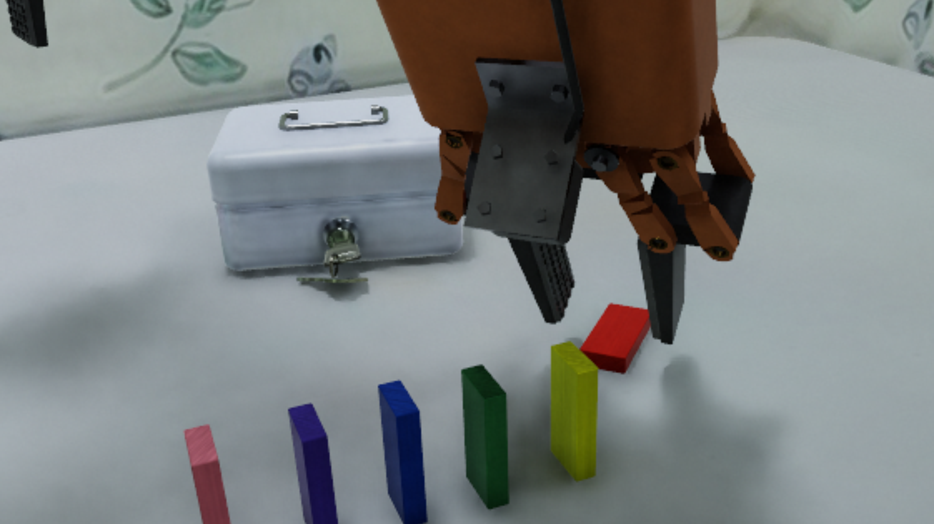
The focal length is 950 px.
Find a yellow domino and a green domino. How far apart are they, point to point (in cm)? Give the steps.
Yellow domino: pixel (571, 386), depth: about 30.1 cm
Green domino: pixel (481, 388), depth: about 28.9 cm
Gap across the image: about 2.9 cm
Depth gap = 30.1 - 28.9 = 1.2 cm
Distance = sqrt(gap across the image^2 + depth gap^2) = sqrt(2.9^2 + 1.2^2) = 3.1 cm
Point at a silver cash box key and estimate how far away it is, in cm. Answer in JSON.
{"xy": [338, 255], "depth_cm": 44.3}
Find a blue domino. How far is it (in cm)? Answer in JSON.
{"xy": [403, 423], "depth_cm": 28.0}
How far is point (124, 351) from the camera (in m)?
0.406
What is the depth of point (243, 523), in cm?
30.3
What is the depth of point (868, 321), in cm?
40.0
